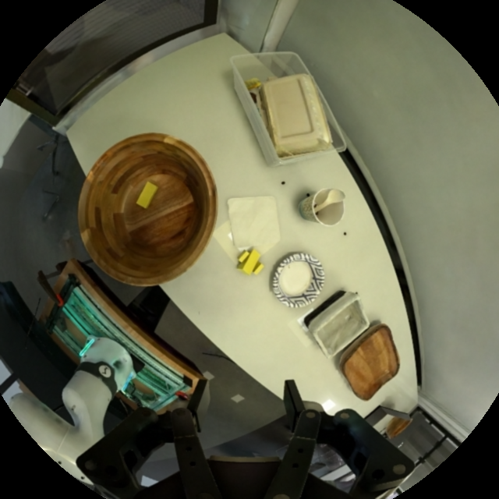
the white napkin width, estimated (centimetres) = 12.6
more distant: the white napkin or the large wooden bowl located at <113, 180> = white napkin
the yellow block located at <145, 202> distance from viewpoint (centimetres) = 42.7
